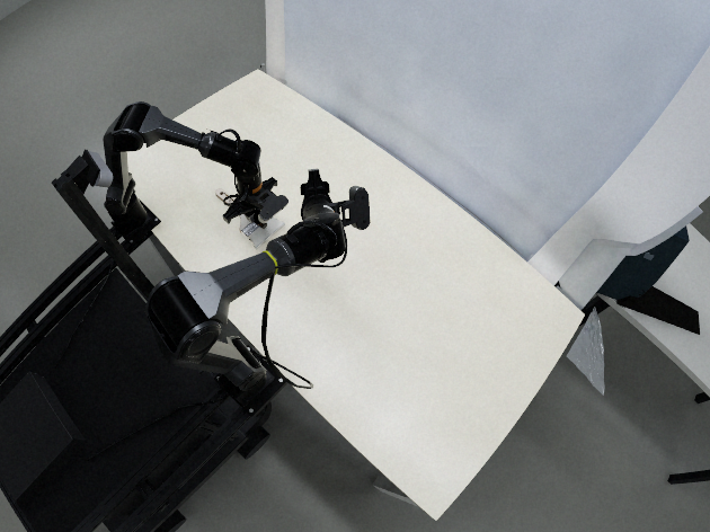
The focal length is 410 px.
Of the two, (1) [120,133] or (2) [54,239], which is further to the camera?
(2) [54,239]

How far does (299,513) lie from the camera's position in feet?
4.538

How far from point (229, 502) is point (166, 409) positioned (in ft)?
2.583

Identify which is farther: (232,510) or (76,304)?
(232,510)

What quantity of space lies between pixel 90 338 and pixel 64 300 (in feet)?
0.471

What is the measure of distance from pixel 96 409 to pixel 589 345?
1.320 meters

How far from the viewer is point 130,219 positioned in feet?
3.234

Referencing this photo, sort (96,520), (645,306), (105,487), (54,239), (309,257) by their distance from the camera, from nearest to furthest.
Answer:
1. (309,257)
2. (96,520)
3. (105,487)
4. (645,306)
5. (54,239)

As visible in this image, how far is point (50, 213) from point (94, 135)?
0.624m

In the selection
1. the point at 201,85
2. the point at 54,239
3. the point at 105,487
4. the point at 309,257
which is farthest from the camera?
the point at 201,85

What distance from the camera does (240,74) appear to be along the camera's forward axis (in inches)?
99.10

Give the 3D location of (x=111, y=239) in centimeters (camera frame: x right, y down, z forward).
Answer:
(-43.8, -5.1, 64.9)

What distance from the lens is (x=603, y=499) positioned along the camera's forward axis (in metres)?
1.455

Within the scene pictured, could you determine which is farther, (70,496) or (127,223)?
(127,223)

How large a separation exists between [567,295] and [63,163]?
108.14 inches

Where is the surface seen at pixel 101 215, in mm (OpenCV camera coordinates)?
(-1369, -286, 1927)

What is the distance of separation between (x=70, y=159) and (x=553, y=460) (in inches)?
124.11

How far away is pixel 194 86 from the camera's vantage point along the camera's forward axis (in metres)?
2.446

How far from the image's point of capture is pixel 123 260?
2.353ft

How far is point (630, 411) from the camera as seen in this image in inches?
65.33

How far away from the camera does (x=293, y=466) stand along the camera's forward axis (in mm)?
1471

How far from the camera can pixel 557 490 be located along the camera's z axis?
1.477m

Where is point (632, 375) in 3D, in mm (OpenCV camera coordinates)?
(1455, 550, 1749)
